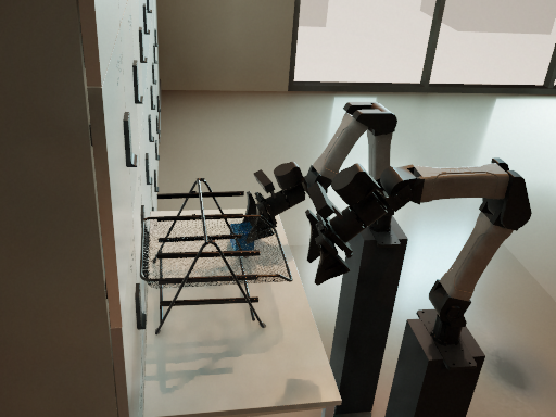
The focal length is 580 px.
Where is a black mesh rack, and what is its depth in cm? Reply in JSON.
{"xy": [249, 253], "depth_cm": 126.0}
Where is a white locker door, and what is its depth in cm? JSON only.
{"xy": [103, 101], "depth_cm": 82.1}
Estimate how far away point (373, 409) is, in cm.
214.0
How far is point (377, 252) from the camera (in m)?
1.77
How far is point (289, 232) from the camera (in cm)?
317.9
